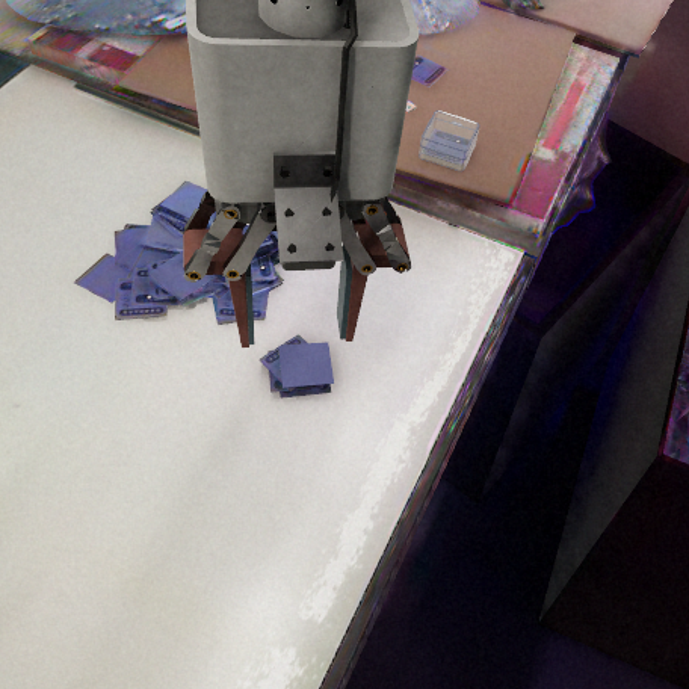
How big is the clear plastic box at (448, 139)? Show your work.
Actual span ≈ 4.0 cm
Edges: (423, 132), (474, 148)
Apparent span = √((474 - 423)² + (148 - 132)²) = 53 px
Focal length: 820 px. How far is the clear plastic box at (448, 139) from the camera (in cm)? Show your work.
Depth = focal length · actual span / apparent span = 820 · 4.0 / 53 = 61.9 cm
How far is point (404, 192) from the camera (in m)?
0.63
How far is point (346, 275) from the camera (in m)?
0.43
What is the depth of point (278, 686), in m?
0.41
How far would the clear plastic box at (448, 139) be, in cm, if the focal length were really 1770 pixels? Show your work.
Depth = focal length · actual span / apparent span = 1770 · 4.0 / 53 = 133.6 cm
